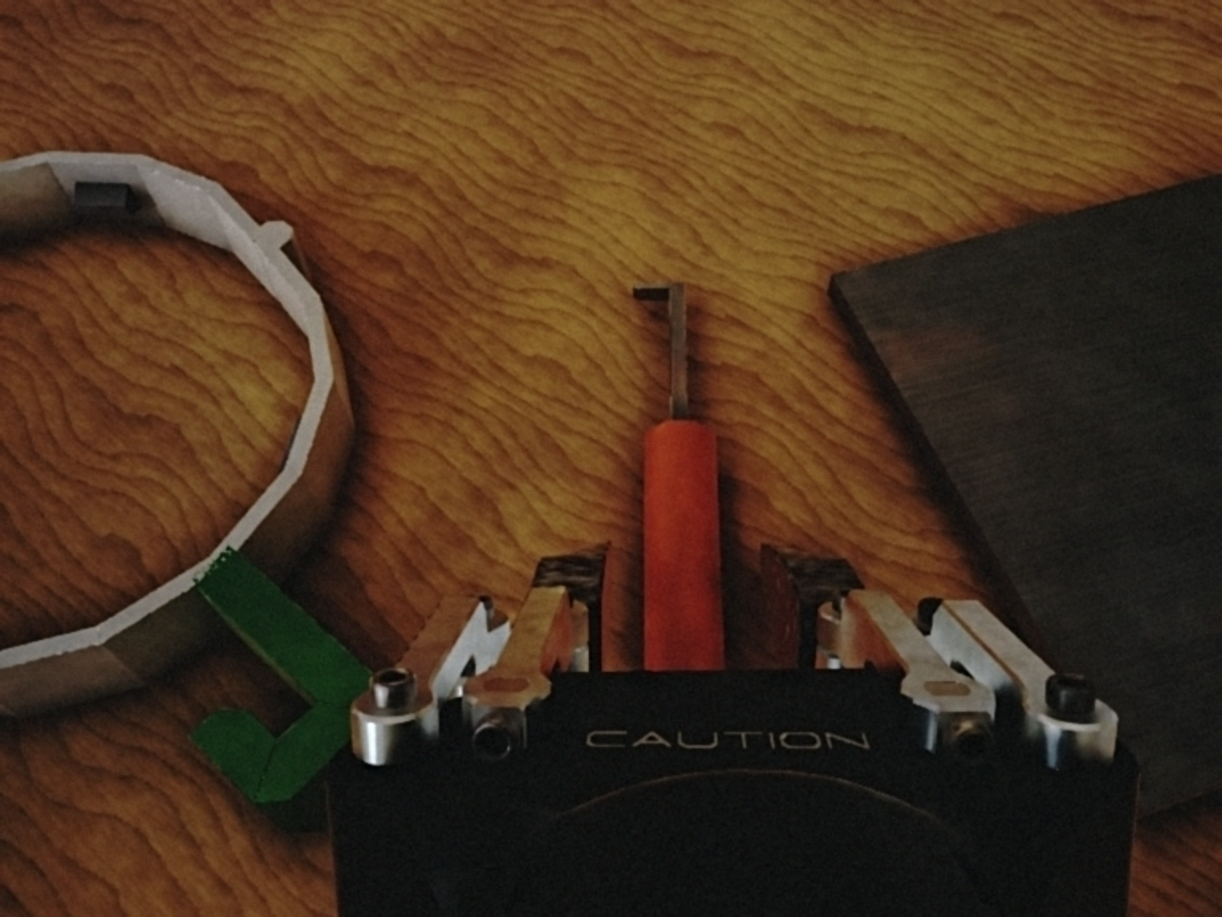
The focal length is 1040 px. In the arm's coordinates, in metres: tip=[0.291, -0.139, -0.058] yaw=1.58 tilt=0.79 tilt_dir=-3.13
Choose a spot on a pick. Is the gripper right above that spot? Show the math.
Pick: pixel (688, 487)
Where the gripper would land: (683, 578)
Gap right in the image ≈ 0.000 m
Gap up in the image ≈ 0.015 m
Image right, in the arm's axes = (cos(yaw), sin(yaw)) = (cos(1.58), sin(1.58)) = (-0.009, 1.000)
Image up, in the arm's axes = (-sin(yaw), cos(yaw)) = (-1.000, -0.009)
Move = gap right × image right + gap up × image up = 0.000 × (-0.009, 1.000) + 0.015 × (-1.000, -0.009) = (-0.015, 0.000) m
New position = tip + move = (0.291, -0.139) + (-0.015, 0.000) = (0.276, -0.139) m
Length of the move = √((-0.015)² + 0.000²) = 0.015 m
Lined up (within 0.02 m)? 0.015 < 0.02, so yes
